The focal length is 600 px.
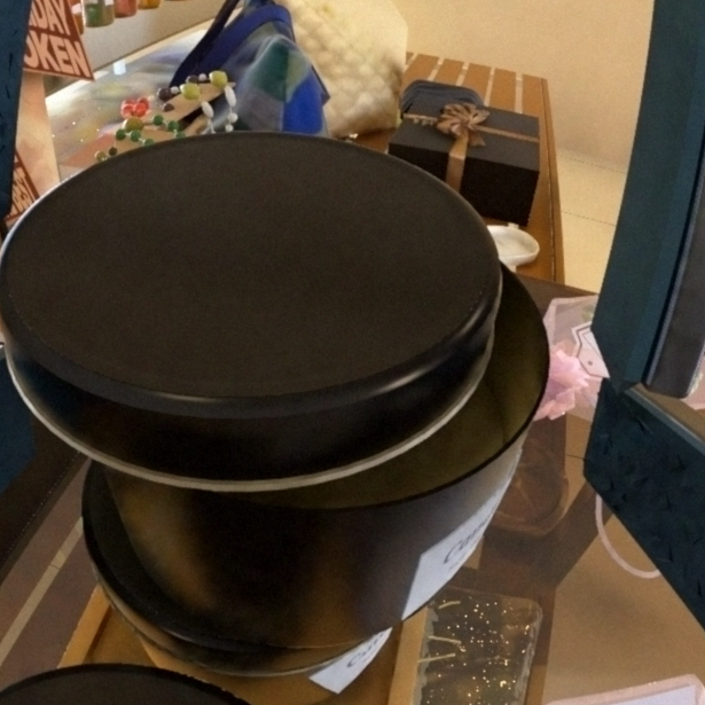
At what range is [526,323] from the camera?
0.09 m

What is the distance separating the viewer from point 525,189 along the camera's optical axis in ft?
3.14

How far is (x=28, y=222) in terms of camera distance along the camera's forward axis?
2.77 inches

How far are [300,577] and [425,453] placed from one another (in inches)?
1.23

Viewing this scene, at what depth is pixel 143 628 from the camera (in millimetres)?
88

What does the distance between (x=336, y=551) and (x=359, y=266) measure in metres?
0.03

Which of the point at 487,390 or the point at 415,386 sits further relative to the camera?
the point at 487,390

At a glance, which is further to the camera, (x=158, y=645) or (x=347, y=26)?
(x=347, y=26)

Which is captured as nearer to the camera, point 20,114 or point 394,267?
point 394,267

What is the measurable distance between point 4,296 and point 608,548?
0.21 metres

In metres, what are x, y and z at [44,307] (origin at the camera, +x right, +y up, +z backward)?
(-0.033, 0.005, -0.059)

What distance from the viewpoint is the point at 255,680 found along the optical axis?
9.5 centimetres

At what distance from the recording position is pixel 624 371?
0.206ft

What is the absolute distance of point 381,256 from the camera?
71 mm

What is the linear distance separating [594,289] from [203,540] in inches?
77.45

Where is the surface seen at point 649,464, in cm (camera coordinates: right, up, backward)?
(4.2, -1.6, -7.8)

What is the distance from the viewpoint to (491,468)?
0.06 m

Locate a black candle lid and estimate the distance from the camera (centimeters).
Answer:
(280, 377), 5.5 centimeters
